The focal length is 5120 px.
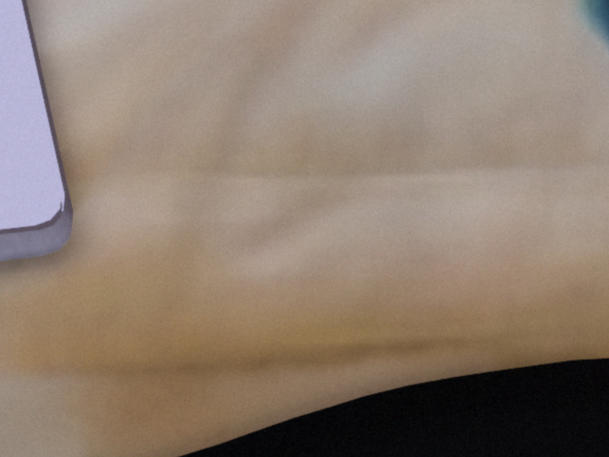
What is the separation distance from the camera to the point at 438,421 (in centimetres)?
104.5

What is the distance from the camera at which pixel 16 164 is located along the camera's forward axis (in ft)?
3.529

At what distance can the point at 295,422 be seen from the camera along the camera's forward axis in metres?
1.045

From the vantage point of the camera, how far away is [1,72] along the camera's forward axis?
1090 millimetres

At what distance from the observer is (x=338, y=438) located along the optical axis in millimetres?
1040

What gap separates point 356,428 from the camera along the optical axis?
1.043m

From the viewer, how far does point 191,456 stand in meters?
1.038

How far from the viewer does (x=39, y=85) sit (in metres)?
1.089
